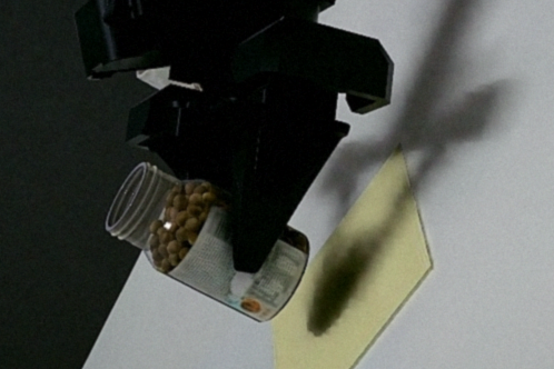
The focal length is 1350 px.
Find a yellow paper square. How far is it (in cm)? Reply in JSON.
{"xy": [320, 312], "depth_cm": 65.7}
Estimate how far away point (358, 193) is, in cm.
69.9
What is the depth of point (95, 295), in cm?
235.7
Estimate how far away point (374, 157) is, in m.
0.706
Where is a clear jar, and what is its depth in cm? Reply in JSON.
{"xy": [191, 253], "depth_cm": 60.3}
